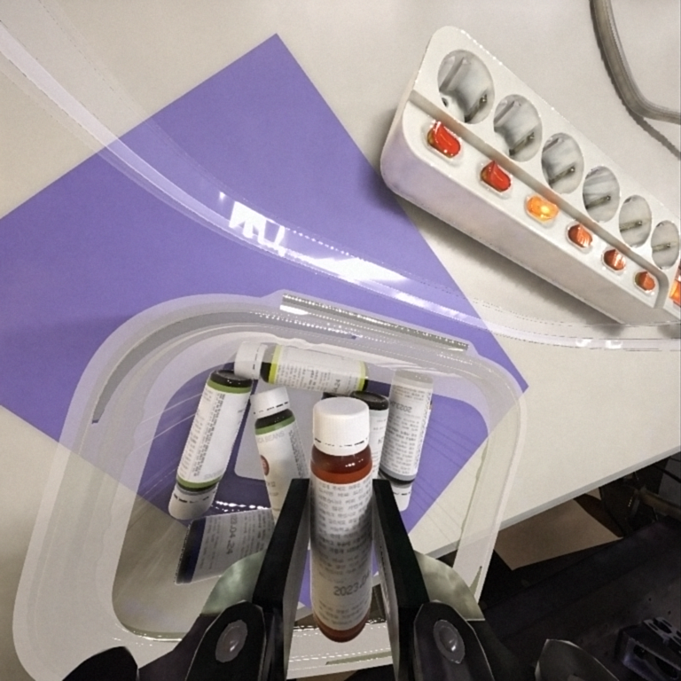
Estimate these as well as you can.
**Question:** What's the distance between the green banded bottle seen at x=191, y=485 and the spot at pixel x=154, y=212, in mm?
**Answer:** 155 millimeters

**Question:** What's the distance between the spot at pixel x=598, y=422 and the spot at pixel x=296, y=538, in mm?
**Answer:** 333 millimeters

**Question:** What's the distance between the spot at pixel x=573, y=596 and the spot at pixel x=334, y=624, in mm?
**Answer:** 315 millimeters

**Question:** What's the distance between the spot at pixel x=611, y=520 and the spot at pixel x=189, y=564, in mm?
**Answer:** 554 millimeters

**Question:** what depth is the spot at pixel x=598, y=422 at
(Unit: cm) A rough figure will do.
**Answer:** 21 centimeters

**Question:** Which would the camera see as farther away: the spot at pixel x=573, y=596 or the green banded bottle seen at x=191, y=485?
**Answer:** the spot at pixel x=573, y=596

